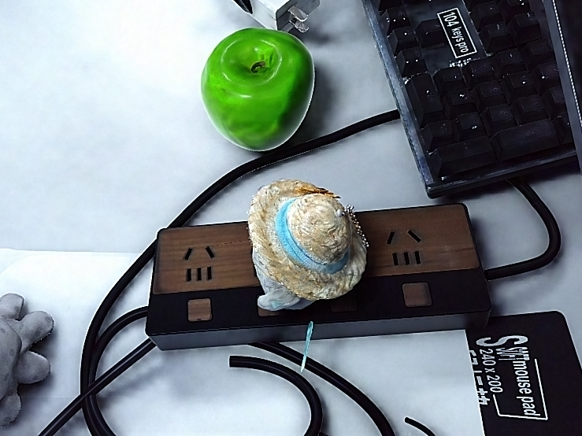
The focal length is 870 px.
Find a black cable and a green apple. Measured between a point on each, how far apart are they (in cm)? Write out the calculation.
Black cable: at (334, 137), depth ≈ 59.6 cm
Green apple: at (274, 79), depth ≈ 55.3 cm
Offset across the image ≈ 5.7 cm
Depth offset = 59.6 - 55.3 = 4.3 cm
Total distance = sqrt(offset across the image^2 + depth offset^2) = sqrt(5.7^2 + 4.3^2) = 7.1 cm
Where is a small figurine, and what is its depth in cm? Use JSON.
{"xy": [298, 256], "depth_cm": 46.7}
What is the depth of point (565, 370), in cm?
49.6
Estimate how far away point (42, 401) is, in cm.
53.7
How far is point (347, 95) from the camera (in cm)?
62.1
